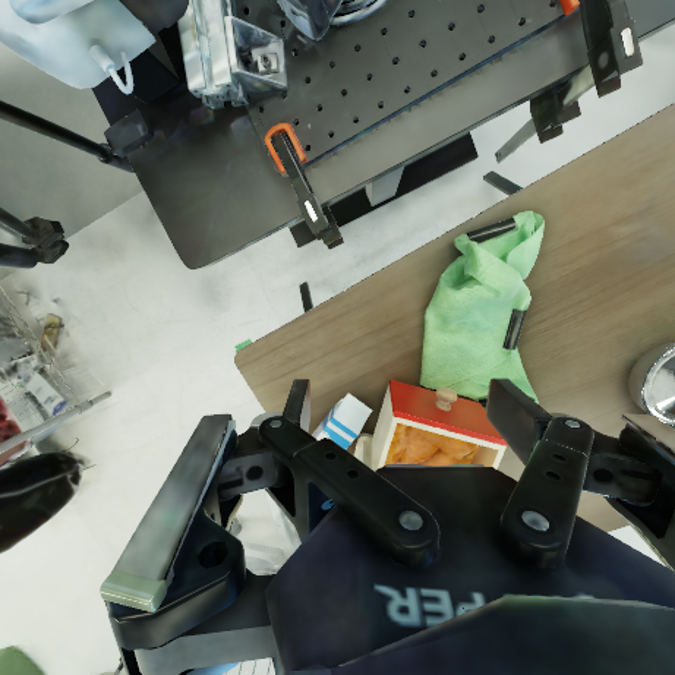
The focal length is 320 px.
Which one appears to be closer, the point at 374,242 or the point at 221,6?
the point at 221,6

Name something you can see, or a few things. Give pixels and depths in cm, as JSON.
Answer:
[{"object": "green cloth", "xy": [479, 312], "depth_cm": 34.8}, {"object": "silver pot", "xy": [636, 372], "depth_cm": 37.1}]

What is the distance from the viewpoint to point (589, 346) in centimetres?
38.1

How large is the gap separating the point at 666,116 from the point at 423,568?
1.588 ft

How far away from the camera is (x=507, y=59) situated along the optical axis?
0.28m

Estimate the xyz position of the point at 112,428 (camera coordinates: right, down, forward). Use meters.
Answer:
(-0.944, 0.379, 1.329)

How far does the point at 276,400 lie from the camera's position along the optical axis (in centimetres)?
43.8

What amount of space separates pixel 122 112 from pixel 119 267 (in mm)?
1032

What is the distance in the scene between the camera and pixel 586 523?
7.5 cm

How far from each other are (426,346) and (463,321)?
51 mm

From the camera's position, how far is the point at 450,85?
293mm

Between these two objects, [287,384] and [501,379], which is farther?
[287,384]

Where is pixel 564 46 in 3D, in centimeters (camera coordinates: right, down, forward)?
(19.5, -25.1, 27.8)

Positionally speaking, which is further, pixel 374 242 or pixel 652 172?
pixel 374 242

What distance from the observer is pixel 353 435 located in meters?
0.40

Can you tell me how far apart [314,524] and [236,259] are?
1134 millimetres

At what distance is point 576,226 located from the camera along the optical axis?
354 millimetres

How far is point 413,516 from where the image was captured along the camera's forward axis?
6.8cm
